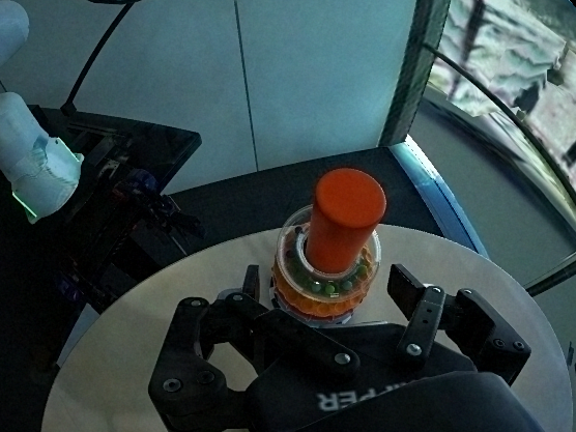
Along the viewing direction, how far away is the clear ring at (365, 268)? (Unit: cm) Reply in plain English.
The distance between the lens and the clear ring at (365, 268) is 18 cm.
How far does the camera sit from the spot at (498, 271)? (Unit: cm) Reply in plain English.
From the lens, the spot at (498, 271) is about 31 cm away.
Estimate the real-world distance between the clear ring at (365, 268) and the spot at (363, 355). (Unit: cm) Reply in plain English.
distance from the clear ring at (365, 268) to the spot at (363, 355) is roughly 11 cm
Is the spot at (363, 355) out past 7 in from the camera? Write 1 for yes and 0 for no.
0
